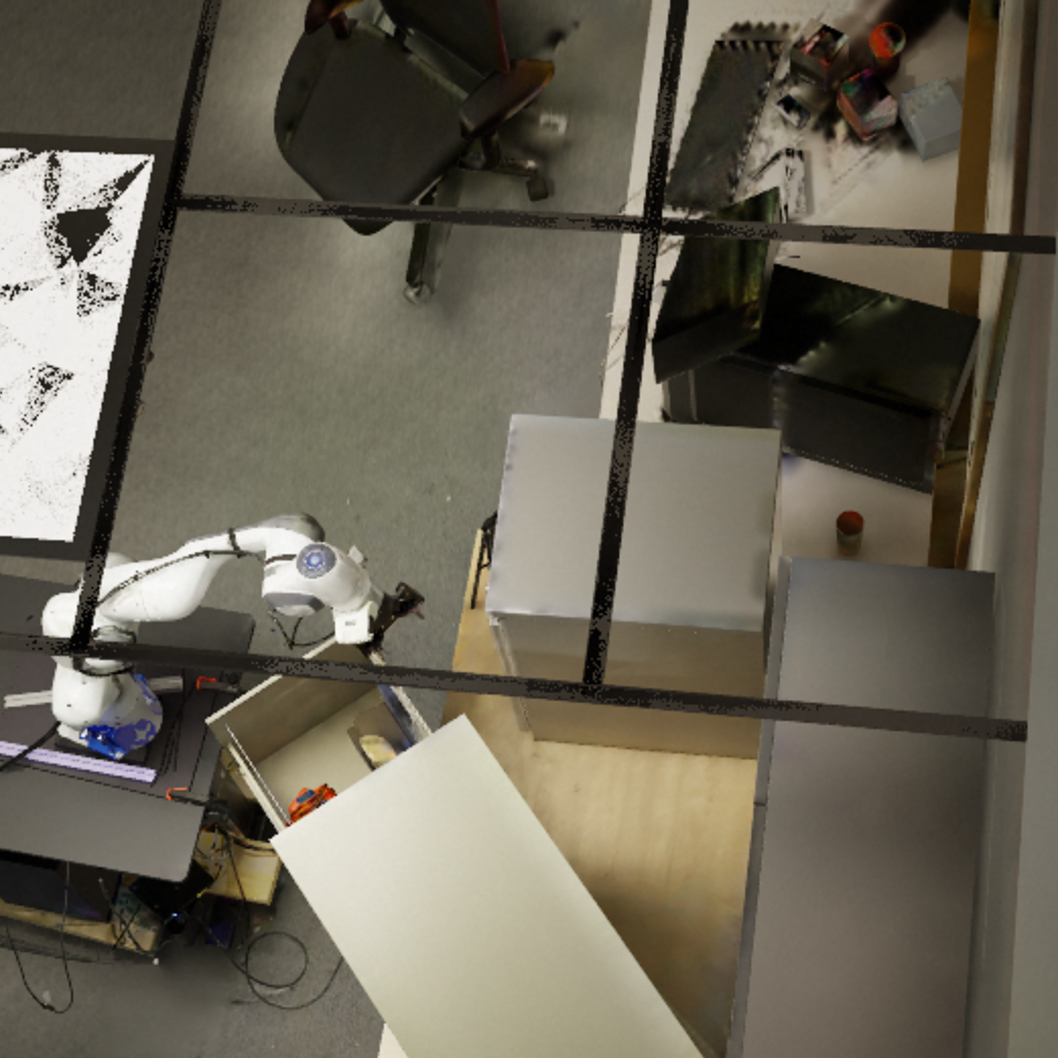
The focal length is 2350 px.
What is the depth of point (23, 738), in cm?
497.5
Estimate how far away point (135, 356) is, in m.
2.90
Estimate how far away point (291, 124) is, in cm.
577.1
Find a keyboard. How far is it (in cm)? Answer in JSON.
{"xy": [734, 94], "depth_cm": 531.5}
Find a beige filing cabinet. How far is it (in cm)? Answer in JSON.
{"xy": [486, 1032], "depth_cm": 366.4}
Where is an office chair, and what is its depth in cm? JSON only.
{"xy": [374, 106], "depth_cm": 574.9}
